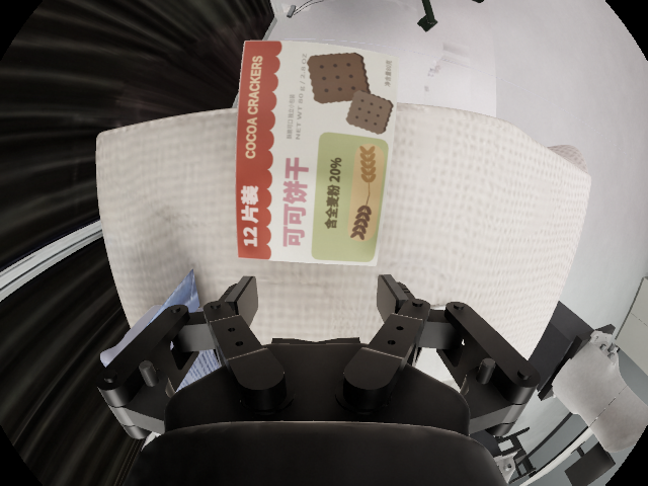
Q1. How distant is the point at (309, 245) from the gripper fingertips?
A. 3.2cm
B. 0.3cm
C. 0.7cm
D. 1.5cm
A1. A. 3.2cm

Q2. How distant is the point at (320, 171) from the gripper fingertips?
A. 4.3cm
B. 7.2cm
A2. B. 7.2cm

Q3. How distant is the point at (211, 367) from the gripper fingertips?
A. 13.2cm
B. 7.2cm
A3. A. 13.2cm

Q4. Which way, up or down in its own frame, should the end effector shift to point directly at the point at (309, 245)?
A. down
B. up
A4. B. up

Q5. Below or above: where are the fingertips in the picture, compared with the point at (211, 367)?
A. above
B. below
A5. A. above

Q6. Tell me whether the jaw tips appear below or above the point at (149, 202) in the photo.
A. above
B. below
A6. B. below

